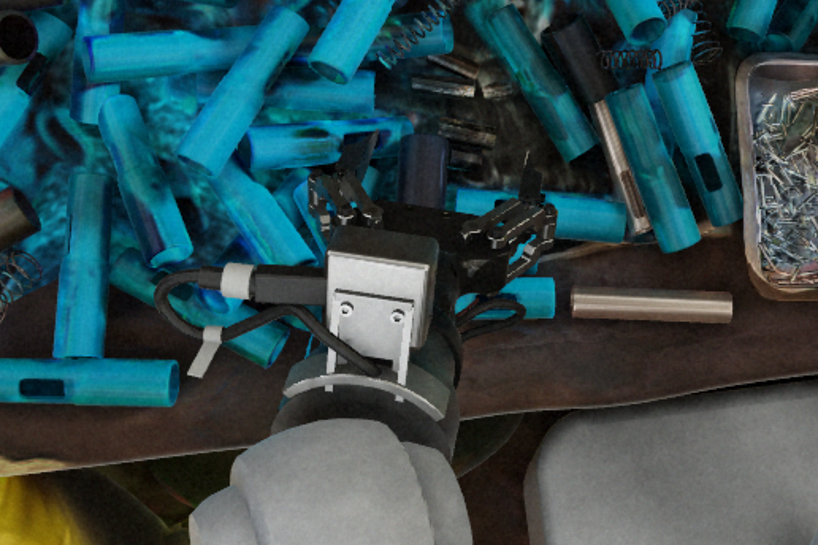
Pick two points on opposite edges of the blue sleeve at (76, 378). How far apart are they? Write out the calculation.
Physical size: about 2.8 cm
Endpoints: (76, 405), (77, 359)
Apparent size = sqrt((77 - 76)^2 + (405 - 359)^2) = 46 px
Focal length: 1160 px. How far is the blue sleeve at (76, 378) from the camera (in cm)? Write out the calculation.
Distance from the camera = focal length * physical size / apparent size = 1160 * 2.8 / 46 = 70.6 cm
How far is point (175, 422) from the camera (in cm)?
75.8
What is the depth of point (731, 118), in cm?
83.3
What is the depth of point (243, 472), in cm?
41.3
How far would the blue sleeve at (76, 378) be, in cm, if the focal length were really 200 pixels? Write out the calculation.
Distance from the camera = focal length * physical size / apparent size = 200 * 2.8 / 46 = 12.2 cm
